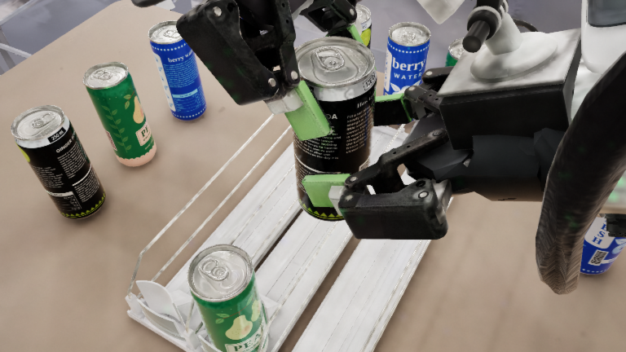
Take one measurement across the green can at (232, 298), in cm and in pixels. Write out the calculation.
True span ≈ 5.1 cm
Endpoints: (196, 307), (259, 293)
Span in pixels = √((259 - 196)² + (307 - 293)²) = 65 px
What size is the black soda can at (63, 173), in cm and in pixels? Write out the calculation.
True span ≈ 13.8 cm
Endpoints: (31, 108), (85, 217)
Span in pixels = √((85 - 31)² + (217 - 108)²) = 122 px
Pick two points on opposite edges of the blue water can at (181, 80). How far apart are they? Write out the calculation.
True span ≈ 13.7 cm
Endpoints: (164, 21), (193, 119)
Span in pixels = √((193 - 164)² + (119 - 21)²) = 102 px
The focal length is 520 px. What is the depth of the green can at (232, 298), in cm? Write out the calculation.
Distance from the camera = focal length · true span / span in pixels = 520 · 5.1 / 65 = 40.8 cm
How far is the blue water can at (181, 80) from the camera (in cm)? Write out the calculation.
Distance from the camera = focal length · true span / span in pixels = 520 · 13.7 / 102 = 69.8 cm
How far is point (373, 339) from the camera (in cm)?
49.8
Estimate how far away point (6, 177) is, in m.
0.674
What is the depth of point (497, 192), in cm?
28.4
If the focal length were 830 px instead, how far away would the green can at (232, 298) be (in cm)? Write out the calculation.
Distance from the camera = focal length · true span / span in pixels = 830 · 5.1 / 65 = 65.1 cm
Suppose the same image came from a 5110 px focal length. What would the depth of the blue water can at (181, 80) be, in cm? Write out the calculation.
Distance from the camera = focal length · true span / span in pixels = 5110 · 13.7 / 102 = 686.3 cm
